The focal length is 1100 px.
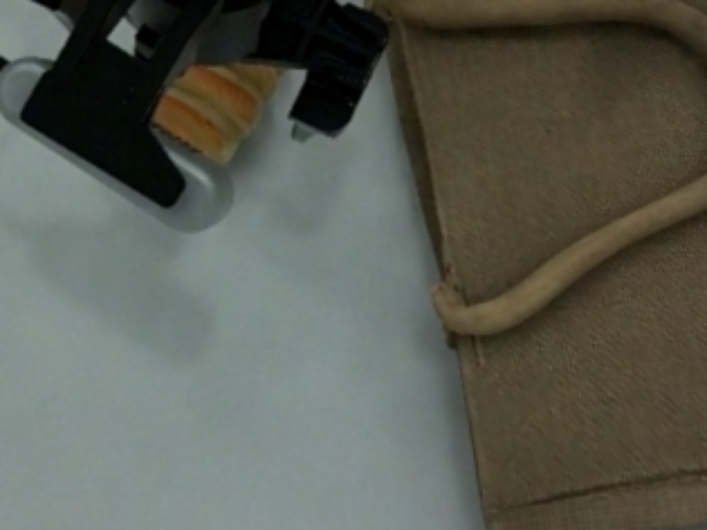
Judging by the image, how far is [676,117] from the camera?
510 millimetres

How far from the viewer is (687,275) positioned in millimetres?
489

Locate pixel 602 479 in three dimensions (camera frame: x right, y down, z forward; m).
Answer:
(0.101, 0.088, 0.469)

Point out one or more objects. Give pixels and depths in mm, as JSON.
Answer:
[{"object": "brown bag", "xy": [620, 302], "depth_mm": 484}]

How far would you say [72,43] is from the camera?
0.348 metres

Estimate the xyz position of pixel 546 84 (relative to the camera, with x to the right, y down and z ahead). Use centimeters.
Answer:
(8.7, -8.3, 51.5)

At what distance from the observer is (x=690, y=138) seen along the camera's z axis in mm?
507

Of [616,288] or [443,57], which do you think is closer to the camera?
[616,288]

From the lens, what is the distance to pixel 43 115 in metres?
0.354

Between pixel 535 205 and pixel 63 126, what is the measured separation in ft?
0.731

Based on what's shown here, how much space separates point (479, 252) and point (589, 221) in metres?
0.051

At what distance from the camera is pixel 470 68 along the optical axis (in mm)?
518

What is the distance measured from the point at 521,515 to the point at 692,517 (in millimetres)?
69

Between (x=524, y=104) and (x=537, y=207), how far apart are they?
0.052 m

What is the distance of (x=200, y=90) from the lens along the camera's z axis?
0.494 metres

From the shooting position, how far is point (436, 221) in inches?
20.14
